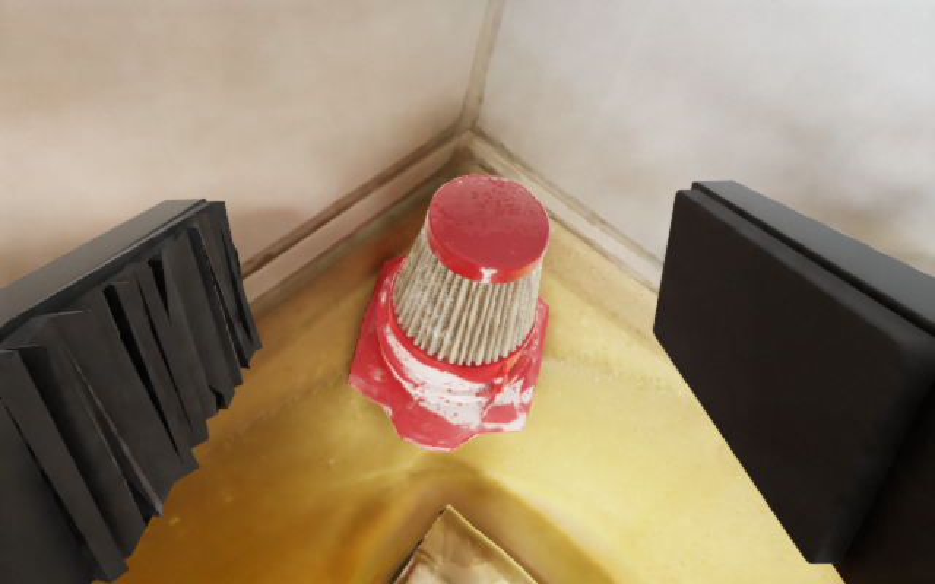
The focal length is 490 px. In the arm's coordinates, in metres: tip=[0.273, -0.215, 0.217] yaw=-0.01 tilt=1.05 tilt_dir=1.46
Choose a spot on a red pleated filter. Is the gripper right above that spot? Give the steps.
Red pleated filter: pixel (420, 346)
Spot straight below the gripper: (387, 521)
Gap right in the image ≈ 0.006 m
Gap up in the image ≈ 0.049 m
Image right, in the arm's axes = (cos(yaw), sin(yaw)) = (cos(-0.01), sin(-0.01)) = (1.000, -0.010)
Image up, in the arm's axes = (-sin(yaw), cos(yaw)) = (0.010, 1.000)
Move = gap right × image right + gap up × image up = 0.006 × (1.000, -0.010) + 0.049 × (0.010, 1.000) = (0.006, 0.049) m
Goal = tip + move = (0.273, -0.215) + (0.006, 0.049) = (0.279, -0.166) m
Length of the move = √(0.006² + 0.049²) = 0.049 m
Lined up (within 0.02 m)? 0.049 ≥ 0.02, so no
